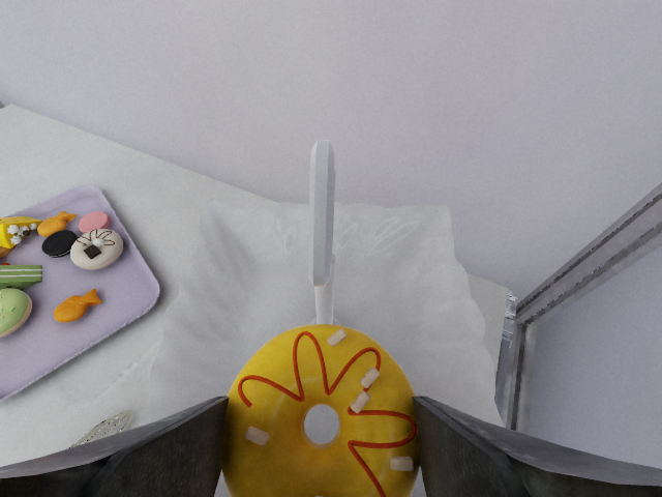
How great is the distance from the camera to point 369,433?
0.310 ft

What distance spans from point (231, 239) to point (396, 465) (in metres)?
0.143

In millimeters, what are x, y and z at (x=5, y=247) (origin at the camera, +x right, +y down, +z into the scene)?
(-495, -1, 471)

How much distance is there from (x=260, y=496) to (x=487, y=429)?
67 mm

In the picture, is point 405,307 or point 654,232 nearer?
point 405,307

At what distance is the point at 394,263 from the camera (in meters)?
0.190

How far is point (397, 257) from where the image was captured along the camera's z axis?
0.627 feet

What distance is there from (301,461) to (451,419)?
0.049 metres

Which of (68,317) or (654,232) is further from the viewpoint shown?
(68,317)

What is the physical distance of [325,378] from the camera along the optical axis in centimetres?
10.0

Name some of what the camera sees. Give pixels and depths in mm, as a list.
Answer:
- orange pastry [42,228]: 483 mm
- black cookie [66,240]: 479 mm
- yellow donut [351,381]: 100 mm

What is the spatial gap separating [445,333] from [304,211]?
0.344ft

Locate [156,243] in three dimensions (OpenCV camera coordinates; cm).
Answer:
(-27.8, -0.7, 49.5)

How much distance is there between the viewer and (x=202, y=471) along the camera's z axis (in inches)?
3.22

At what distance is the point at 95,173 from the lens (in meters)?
0.587

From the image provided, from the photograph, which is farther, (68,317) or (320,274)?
(68,317)

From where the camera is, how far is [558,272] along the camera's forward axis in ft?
1.298

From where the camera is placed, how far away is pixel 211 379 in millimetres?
145
